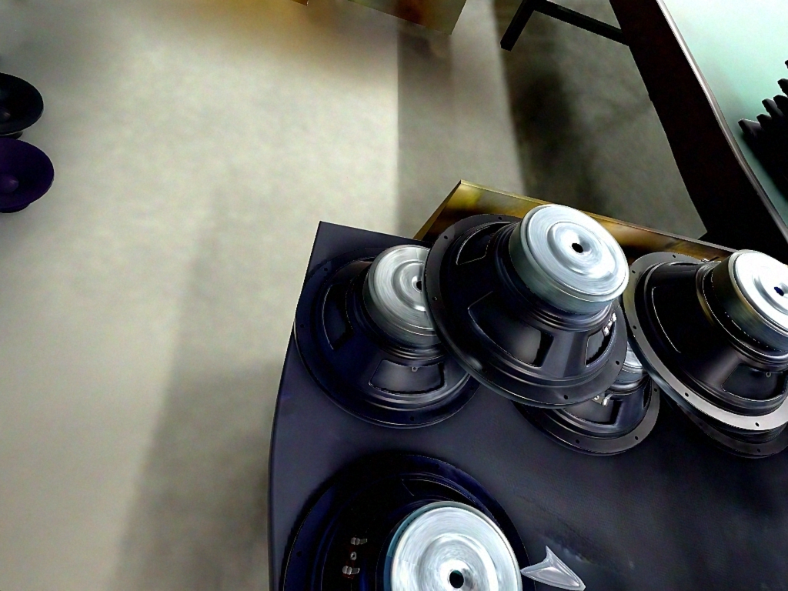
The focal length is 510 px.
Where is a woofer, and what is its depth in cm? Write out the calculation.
Pixel: (498, 270)
Edge pixels: (525, 214), (525, 404)
Span in pixels = 404 - 214 = 190 px
Actual span ~ 15.6 cm
Distance = focal length * actual span / span in pixels = 510 * 15.6 / 190 = 41.9 cm
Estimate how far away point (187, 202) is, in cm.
134.9
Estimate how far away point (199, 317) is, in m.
1.19
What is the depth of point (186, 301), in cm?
120.3
